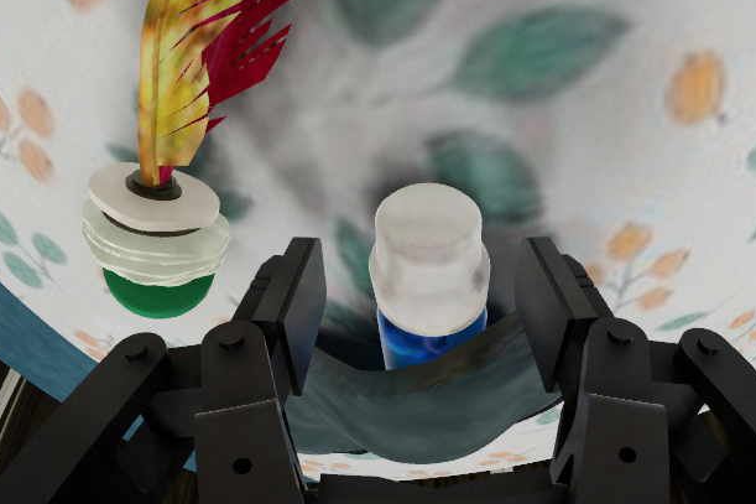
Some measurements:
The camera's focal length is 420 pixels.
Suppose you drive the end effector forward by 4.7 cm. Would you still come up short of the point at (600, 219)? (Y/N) N
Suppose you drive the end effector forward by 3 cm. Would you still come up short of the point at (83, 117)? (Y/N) N
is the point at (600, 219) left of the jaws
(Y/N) N
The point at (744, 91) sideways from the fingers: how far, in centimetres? Right by 9.9 cm
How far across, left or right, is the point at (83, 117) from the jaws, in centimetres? Left by 10.6 cm
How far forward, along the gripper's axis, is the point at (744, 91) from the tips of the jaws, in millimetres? 8 mm
